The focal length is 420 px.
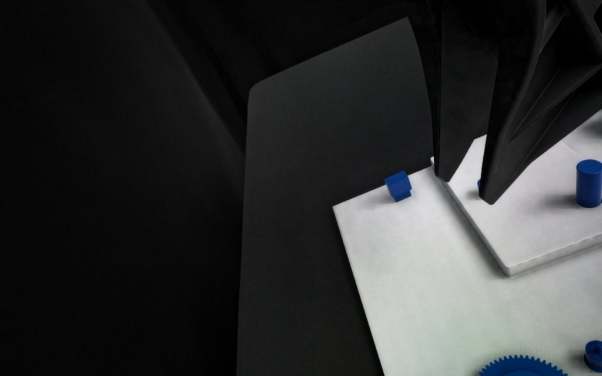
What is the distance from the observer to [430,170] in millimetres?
436

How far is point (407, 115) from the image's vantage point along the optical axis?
0.532 metres

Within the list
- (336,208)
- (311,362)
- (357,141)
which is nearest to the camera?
(311,362)

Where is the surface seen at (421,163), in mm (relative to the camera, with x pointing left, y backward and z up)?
(-131, -458, 27)

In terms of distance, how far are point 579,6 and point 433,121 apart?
0.274ft

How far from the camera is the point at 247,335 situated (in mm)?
385

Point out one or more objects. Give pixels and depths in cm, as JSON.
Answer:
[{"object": "blue peg", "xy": [588, 170], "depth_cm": 30.2}]

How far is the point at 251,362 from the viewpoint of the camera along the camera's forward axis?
36.2cm

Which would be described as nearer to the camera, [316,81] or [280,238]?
[280,238]

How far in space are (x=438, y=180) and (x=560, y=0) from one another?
27.5cm

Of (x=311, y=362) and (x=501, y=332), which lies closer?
(x=501, y=332)

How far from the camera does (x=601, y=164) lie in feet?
0.988

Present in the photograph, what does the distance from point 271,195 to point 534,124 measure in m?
0.354

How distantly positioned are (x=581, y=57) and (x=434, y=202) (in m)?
0.227

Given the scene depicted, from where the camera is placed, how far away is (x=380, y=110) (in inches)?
22.17

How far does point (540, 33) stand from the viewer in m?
0.157

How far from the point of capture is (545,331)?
0.283m

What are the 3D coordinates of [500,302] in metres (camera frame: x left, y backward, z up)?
(-0.146, -0.309, -0.084)
